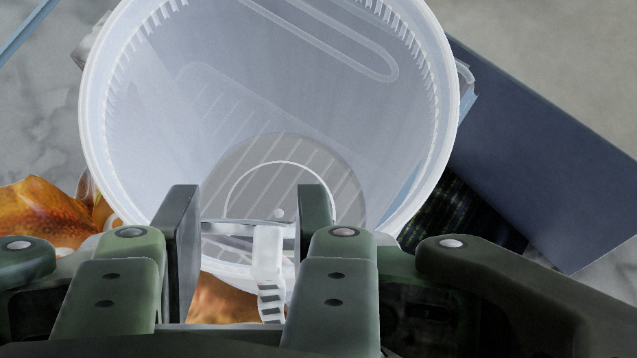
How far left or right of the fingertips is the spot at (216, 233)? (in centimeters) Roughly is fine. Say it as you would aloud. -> one centimetre to the left
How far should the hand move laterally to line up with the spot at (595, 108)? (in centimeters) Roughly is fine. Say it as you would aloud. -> seventeen centimetres to the right
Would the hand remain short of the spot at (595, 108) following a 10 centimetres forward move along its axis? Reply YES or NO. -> YES
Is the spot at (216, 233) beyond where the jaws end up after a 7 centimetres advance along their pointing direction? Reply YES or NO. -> NO
